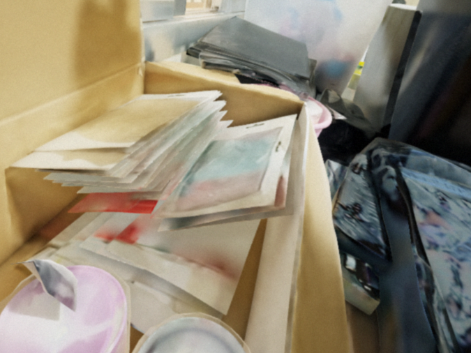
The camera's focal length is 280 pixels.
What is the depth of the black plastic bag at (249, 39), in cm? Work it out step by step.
True span ≈ 23.8 cm
Edge pixels: (213, 27), (308, 60)
Span in the image = √((308 - 213)² + (60 - 27)²) = 101 px
Distance = focal length × true span / span in the image = 280 × 23.8 / 101 = 66.0 cm
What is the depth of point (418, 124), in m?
0.50
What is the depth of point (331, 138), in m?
0.60
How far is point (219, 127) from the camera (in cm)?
40.4
